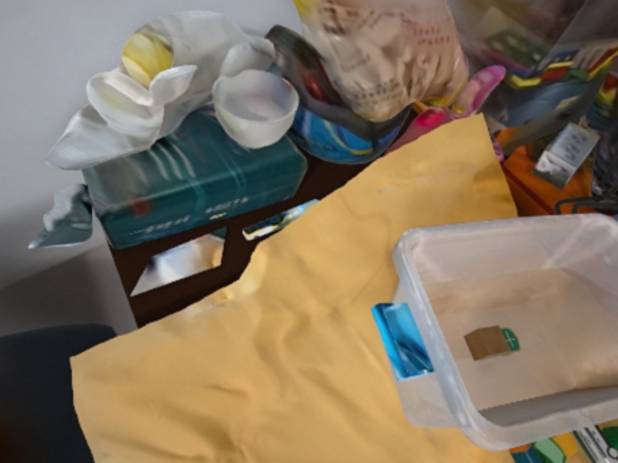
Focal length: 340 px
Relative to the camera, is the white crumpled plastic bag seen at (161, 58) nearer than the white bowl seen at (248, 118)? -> Yep.
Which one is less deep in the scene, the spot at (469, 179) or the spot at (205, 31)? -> spot at (205, 31)
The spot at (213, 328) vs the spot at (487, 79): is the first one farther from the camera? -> Nope.
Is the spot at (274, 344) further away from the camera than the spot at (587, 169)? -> Nope.
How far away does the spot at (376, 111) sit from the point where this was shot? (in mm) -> 454
